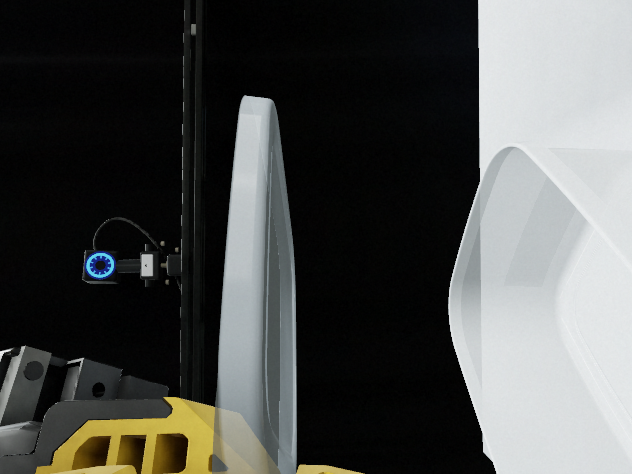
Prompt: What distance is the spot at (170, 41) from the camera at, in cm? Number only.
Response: 103.6

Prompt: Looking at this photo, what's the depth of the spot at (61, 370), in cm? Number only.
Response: 17.0

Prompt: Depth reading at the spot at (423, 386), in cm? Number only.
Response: 98.5

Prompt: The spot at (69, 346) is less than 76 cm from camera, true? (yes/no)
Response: no

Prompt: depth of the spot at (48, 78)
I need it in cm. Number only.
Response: 98.9

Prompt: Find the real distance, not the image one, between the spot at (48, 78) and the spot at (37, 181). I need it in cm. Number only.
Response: 23.2

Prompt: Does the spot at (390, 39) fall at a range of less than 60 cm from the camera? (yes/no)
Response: no

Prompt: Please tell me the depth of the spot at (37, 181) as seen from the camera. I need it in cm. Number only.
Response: 100.8

